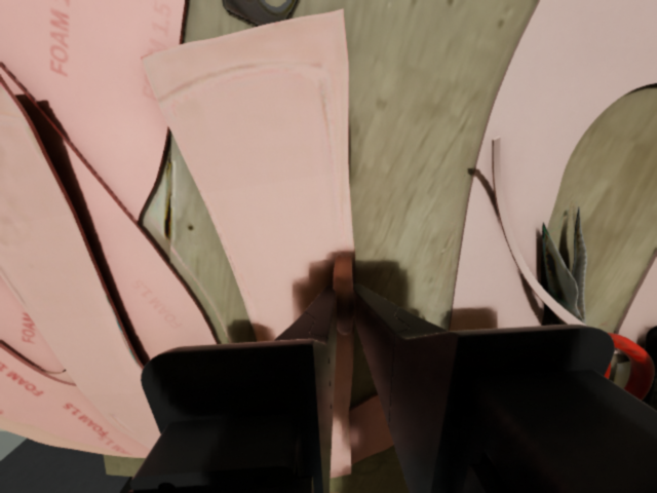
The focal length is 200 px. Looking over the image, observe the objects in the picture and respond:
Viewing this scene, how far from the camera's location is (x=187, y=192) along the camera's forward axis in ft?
0.37

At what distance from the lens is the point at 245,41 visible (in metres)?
0.07

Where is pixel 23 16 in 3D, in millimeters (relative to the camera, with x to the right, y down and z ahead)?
(-136, -102, 88)

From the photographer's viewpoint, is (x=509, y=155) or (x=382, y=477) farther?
(x=382, y=477)

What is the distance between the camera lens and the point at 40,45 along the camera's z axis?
0.09 meters

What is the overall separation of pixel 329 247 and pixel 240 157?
0.06m

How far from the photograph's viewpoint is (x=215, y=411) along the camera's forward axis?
35mm

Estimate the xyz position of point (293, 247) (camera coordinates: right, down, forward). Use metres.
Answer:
(-0.018, 0.000, 0.101)

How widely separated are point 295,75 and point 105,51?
96 millimetres

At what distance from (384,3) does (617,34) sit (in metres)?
0.12

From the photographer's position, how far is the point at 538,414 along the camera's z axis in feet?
0.10

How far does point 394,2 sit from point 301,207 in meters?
0.11

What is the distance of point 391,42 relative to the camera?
0.10 metres

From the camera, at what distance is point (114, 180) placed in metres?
0.11

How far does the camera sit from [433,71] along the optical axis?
0.334 feet

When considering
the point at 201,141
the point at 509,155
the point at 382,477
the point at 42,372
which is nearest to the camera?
the point at 201,141

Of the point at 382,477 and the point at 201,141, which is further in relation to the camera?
the point at 382,477

